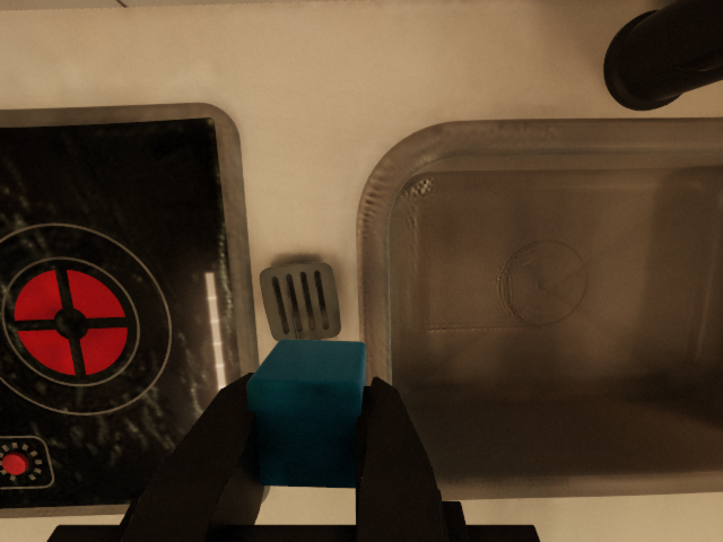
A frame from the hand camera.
I'd like to know which is nearer the camera: the blue block at pixel [328, 385] or the point at [349, 280]. Reply in plain English.
=> In this photo, of the blue block at pixel [328, 385] and the point at [349, 280], the one closer to the camera is the blue block at pixel [328, 385].
Estimate the camera's range to the point at [136, 210]. Reply in plain English.
=> From the lens, the point at [136, 210] is about 15.3 cm away.
Next, the distance between the blue block at pixel [328, 385] and the point at [597, 247]. Reply in plain English.
=> The blue block at pixel [328, 385] and the point at [597, 247] are 21.7 cm apart.
The point at [597, 247] farther than the point at [519, 28] by? Reply in plain English.
=> With the point at [519, 28] set to zero depth, the point at [597, 247] sits at 8.4 cm.
distance camera the point at [111, 273]
Reply in plain English.
=> The estimated depth of the point at [111, 273] from the camera is 15.8 cm.
What distance separates the point at [442, 265] from the point at [349, 280]? Reply in plain English.
=> The point at [442, 265] and the point at [349, 280] are 8.8 cm apart.
Roughly how far is the point at [242, 495] from the point at [111, 273] in the actual scene? Reply in plain English.
=> The straight-line distance between the point at [242, 495] and the point at [111, 273] is 12.5 cm.
